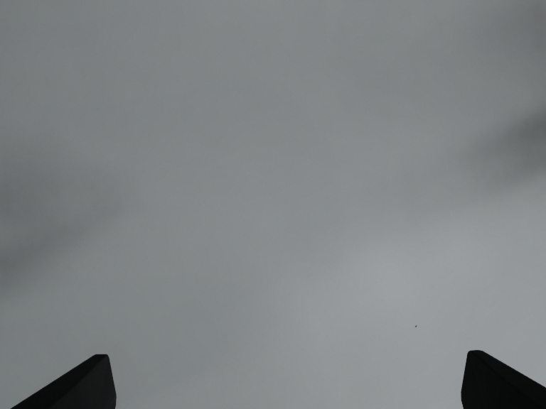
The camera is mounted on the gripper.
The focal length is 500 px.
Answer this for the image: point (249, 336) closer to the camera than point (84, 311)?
No.

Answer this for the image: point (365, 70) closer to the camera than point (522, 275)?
Yes.

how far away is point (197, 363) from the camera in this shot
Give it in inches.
11.8 inches.

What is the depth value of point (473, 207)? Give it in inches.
12.9 inches.

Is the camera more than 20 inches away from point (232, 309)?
No.

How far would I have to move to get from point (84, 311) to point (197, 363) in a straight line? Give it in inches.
3.1 inches.

